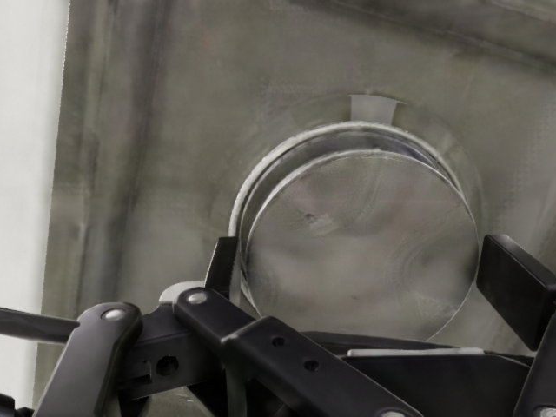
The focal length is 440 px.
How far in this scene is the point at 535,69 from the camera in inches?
6.38

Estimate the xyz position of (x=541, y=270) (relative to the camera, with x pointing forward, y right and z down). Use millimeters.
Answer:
(127, 77, 18)

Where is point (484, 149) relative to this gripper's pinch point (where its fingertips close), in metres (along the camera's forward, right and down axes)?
(0.004, 0.052, -0.037)

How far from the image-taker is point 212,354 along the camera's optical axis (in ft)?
0.359

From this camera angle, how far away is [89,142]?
0.147m

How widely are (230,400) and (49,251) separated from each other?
10.1cm

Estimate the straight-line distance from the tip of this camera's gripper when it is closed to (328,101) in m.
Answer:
0.055

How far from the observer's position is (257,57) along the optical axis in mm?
158

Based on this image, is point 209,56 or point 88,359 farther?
point 209,56

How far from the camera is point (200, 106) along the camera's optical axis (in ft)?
0.538

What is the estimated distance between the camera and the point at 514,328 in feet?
0.441

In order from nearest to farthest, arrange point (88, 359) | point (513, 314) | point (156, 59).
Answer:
point (88, 359) < point (513, 314) < point (156, 59)

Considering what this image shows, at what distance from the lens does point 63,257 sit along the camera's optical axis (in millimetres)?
162

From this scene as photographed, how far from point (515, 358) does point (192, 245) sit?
0.122m

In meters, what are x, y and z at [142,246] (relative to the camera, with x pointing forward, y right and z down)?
(0.183, -0.056, 0.016)

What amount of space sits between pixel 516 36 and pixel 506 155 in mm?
45

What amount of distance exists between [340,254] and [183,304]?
0.211 ft

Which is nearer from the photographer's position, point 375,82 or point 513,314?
point 513,314

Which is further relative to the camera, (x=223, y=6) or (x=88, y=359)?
(x=223, y=6)

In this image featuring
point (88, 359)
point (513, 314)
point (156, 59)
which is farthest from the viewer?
point (156, 59)

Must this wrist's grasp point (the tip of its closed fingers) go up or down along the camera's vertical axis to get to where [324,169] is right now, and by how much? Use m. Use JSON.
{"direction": "up", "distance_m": 0.027}

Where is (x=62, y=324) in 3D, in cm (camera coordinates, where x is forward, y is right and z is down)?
(9.7, -4.7, 2.5)

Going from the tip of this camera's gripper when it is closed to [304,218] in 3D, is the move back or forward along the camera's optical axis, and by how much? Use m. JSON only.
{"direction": "back", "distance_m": 0.021}

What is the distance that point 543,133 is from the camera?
17.0 cm

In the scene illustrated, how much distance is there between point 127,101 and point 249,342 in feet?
0.342

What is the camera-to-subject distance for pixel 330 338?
12.6cm

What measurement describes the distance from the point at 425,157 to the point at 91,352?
12.9cm
